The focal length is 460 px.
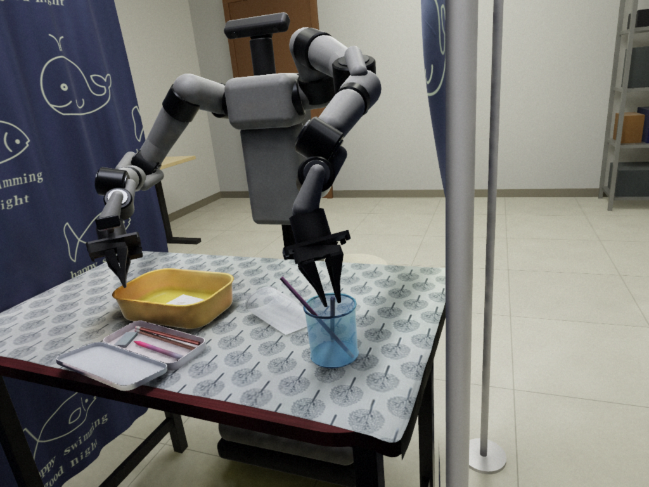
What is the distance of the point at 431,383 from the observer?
1.14m

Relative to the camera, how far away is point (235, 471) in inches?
60.09

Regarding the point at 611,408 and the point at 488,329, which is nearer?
the point at 488,329

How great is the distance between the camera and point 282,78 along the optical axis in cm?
115.0

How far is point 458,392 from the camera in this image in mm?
410

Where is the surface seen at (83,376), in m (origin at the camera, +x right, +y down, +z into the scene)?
(-0.425, 0.236, 0.806)

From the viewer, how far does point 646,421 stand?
1.57m

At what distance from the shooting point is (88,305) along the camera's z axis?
1092 mm

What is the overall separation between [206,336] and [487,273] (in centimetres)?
78.4

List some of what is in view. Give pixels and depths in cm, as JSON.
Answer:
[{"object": "white translucent bag", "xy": [261, 306], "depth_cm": 90.9}, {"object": "yellow container", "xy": [168, 282], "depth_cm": 110.1}]

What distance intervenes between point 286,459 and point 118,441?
2.363 feet

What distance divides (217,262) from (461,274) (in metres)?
1.00

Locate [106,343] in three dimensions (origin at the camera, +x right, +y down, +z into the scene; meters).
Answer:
(-0.420, 0.192, 0.877)

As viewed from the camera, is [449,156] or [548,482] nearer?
[449,156]

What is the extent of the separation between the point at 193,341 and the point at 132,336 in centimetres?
15.7

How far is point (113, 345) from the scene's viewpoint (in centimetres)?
86.3

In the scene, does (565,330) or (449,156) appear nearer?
(449,156)

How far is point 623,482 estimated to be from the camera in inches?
53.40
